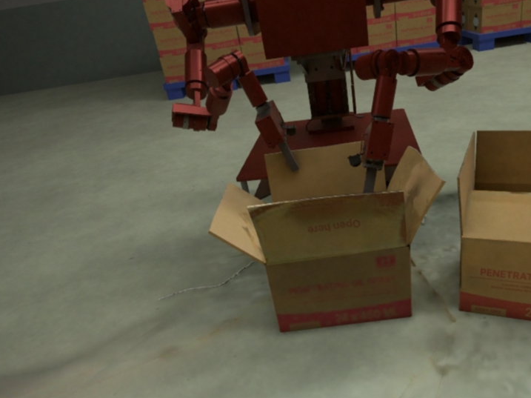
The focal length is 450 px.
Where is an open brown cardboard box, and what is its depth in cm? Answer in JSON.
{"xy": [341, 250], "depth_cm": 100.1}
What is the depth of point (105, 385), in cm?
104.9
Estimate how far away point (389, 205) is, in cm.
93.5
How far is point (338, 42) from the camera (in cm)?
128.3
